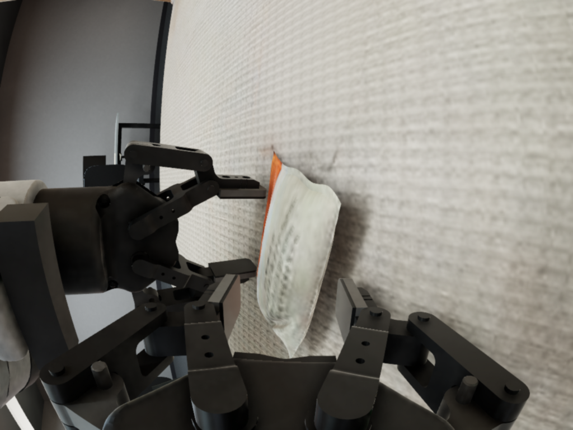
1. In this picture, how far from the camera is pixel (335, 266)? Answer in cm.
17.2 centimeters.
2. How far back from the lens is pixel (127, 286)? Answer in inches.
7.4 inches.
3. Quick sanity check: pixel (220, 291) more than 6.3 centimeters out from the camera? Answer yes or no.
Yes.
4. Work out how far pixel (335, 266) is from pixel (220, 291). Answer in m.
0.076 meters.
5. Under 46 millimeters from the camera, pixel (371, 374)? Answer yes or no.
No.
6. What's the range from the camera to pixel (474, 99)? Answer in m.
0.095 meters.
